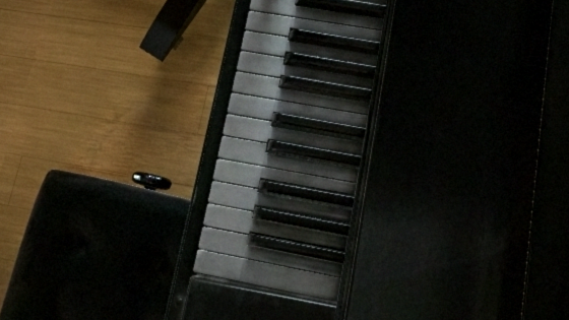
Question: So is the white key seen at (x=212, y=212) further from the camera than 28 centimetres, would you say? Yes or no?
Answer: yes

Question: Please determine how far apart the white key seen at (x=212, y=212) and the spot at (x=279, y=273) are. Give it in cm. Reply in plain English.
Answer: The real-world distance between the white key seen at (x=212, y=212) and the spot at (x=279, y=273) is approximately 9.0 centimetres.

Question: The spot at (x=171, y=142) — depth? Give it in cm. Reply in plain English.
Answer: The spot at (x=171, y=142) sits 130.6 centimetres from the camera.

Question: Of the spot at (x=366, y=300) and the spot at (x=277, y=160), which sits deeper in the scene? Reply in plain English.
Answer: As for the spot at (x=366, y=300) and the spot at (x=277, y=160), the farther away is the spot at (x=277, y=160).

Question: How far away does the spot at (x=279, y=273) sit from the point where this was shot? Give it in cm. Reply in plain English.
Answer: In camera coordinates, the spot at (x=279, y=273) has a depth of 48.0 centimetres.

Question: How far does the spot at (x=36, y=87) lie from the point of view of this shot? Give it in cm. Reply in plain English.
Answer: From the look of it, the spot at (x=36, y=87) is 137.6 centimetres from the camera.

